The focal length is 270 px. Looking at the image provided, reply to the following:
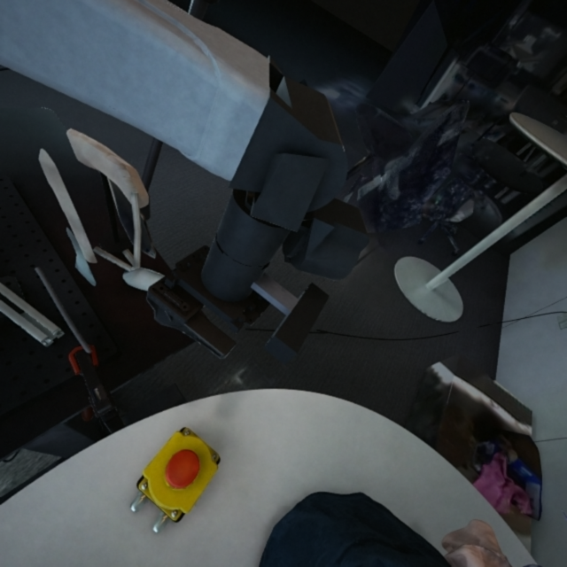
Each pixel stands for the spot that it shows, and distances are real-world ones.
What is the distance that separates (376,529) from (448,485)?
0.997 feet

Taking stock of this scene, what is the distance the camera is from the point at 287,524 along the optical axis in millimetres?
330

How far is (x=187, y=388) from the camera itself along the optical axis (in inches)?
47.53

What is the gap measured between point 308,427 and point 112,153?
514mm

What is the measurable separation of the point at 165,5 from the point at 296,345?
0.741 ft

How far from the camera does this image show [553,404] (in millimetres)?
1410

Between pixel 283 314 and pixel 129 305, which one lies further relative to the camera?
pixel 283 314

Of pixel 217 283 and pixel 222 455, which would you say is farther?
pixel 222 455

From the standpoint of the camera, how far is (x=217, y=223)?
72.98 inches

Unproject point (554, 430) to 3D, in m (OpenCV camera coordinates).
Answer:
(1.306, 0.708, 1.313)

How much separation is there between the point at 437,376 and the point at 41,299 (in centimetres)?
175.4

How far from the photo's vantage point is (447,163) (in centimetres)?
168.1

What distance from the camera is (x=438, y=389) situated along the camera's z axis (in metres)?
1.449

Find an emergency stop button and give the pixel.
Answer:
(176, 480)

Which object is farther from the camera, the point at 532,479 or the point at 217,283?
the point at 532,479

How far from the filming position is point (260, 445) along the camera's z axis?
1.407 ft

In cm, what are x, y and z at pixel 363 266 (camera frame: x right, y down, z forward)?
(62.4, -13.4, 211.6)

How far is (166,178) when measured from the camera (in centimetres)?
194.2

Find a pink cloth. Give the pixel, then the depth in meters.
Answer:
[498,484], 1.075 meters
